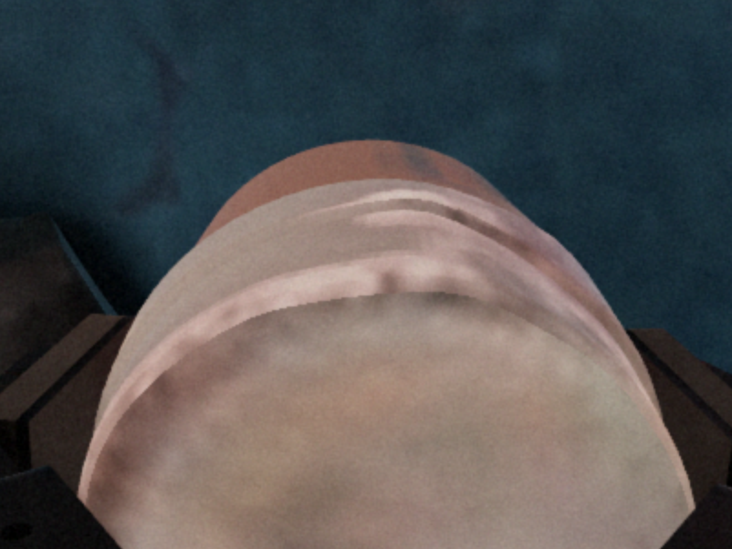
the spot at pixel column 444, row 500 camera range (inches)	4.0
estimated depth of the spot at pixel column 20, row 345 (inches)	9.3
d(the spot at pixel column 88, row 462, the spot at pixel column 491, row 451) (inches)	1.6
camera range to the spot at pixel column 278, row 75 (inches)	10.4
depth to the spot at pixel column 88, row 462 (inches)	4.0
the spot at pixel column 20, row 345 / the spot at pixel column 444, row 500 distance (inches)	6.4
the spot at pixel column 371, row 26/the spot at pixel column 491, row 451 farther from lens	spot at pixel column 371, row 26
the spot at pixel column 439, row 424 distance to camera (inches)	3.9
